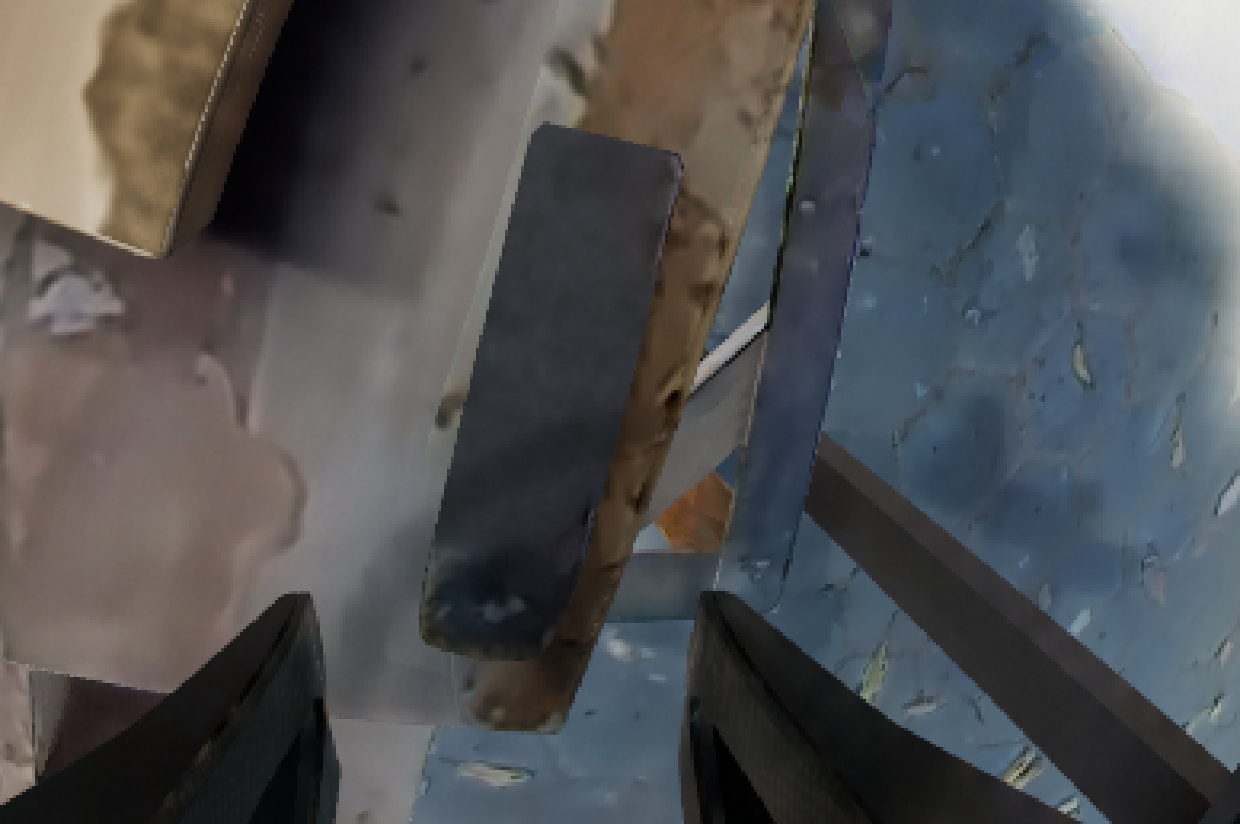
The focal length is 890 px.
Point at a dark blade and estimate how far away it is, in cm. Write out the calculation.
Position in the image: (471, 608)
Opposite edges: (470, 379), (623, 417)
Apparent span = √((623 - 470)² + (417 - 379)²) = 158 px
Actual span ≈ 2.4 cm
Distance from the camera = focal length · actual span / apparent span = 890 · 2.4 / 158 = 13.5 cm
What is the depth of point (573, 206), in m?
0.121
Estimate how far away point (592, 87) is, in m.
0.119
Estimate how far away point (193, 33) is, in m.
0.078
